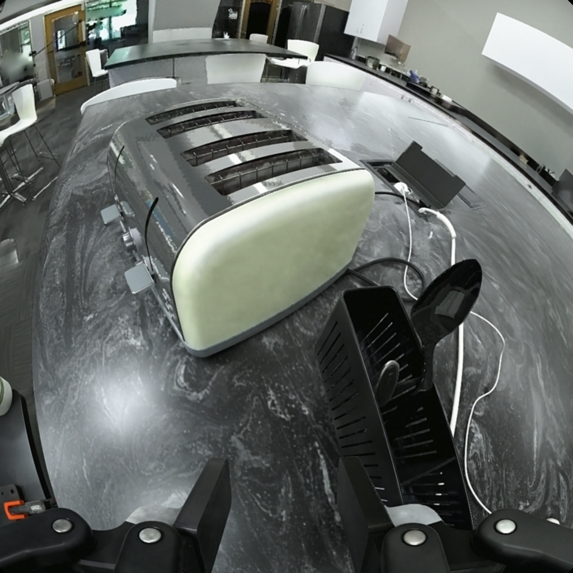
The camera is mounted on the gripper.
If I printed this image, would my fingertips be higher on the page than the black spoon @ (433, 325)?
No.
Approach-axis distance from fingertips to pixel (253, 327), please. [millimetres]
213mm.
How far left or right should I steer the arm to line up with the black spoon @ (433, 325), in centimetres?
12.4cm to the right.
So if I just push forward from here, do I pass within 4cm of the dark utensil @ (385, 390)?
No.
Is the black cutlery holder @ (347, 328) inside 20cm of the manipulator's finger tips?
Yes.
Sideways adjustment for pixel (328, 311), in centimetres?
5.5cm to the right.
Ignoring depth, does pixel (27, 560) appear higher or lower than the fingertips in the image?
Lower.
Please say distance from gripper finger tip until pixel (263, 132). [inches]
13.8in.
